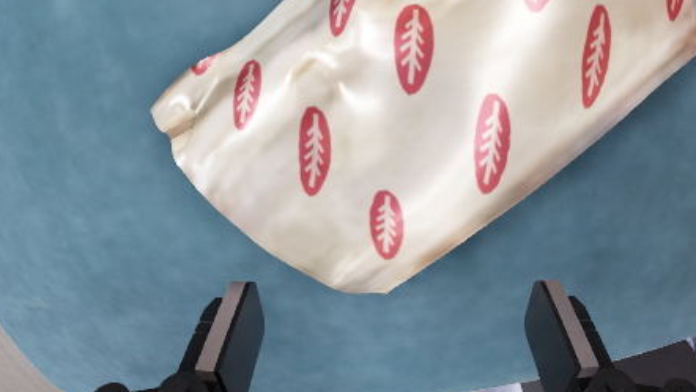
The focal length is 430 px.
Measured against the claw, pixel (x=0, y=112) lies left.
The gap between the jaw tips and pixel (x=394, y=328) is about six centimetres.
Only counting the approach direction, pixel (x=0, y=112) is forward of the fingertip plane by two centimetres.
